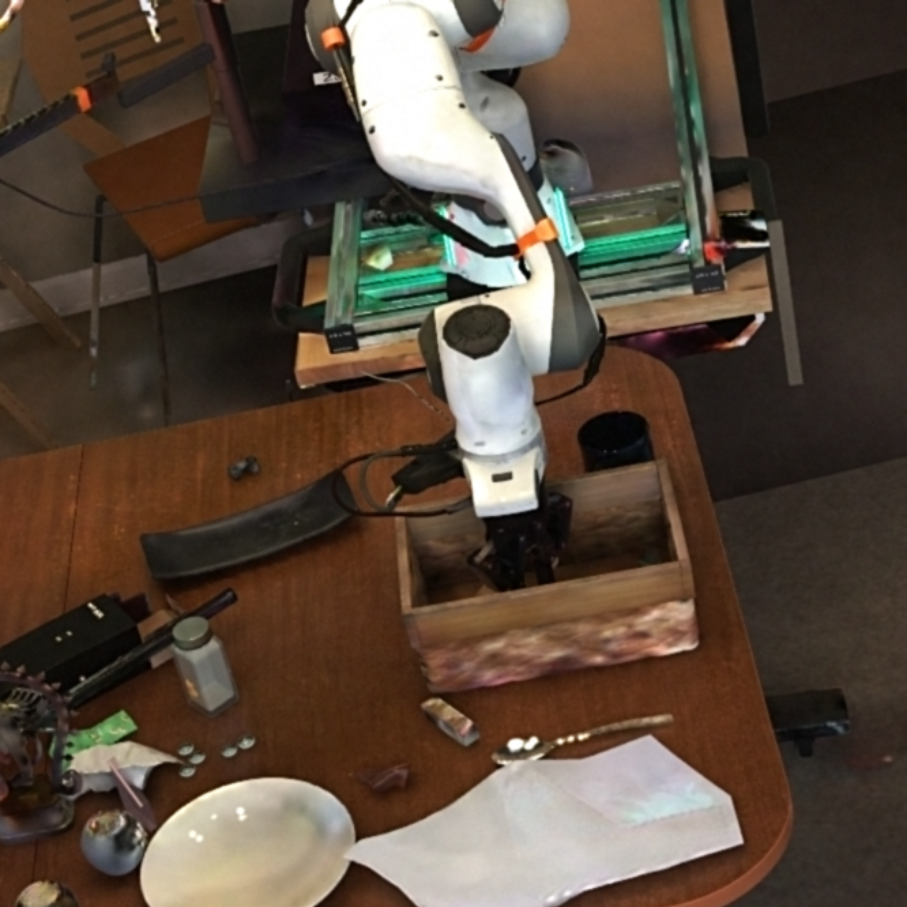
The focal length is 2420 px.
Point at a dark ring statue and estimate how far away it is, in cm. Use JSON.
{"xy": [18, 816], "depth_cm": 253.1}
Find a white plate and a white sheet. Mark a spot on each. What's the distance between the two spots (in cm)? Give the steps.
White plate: pixel (289, 831), depth ≈ 245.2 cm
White sheet: pixel (624, 796), depth ≈ 238.7 cm
Difference in the image plane ≈ 33.3 cm
Depth difference = 245.2 - 238.7 = 6.5 cm
Distance = √(difference in the image plane² + depth difference²) = √(33.3² + 6.5²) = 33.9 cm
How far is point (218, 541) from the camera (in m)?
2.89
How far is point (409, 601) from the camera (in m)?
2.53
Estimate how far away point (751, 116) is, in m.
3.31
